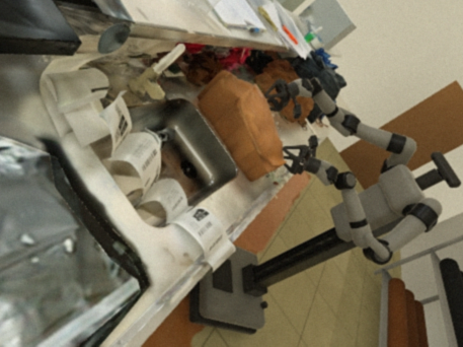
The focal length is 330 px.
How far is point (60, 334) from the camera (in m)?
0.459
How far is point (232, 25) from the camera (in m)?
1.031
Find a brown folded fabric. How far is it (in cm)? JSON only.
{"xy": [269, 136], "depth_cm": 111.6}
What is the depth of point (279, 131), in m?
1.528
